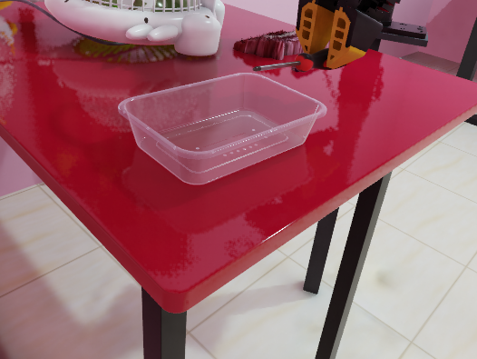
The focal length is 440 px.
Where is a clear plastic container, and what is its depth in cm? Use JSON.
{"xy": [160, 129], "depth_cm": 42.9}
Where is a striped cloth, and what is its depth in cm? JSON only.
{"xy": [258, 46], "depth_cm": 66.3}
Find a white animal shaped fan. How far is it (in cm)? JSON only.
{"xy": [199, 19], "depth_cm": 60.8}
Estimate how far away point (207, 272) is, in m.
0.28
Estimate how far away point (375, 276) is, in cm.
130.7
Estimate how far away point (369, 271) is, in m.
1.32
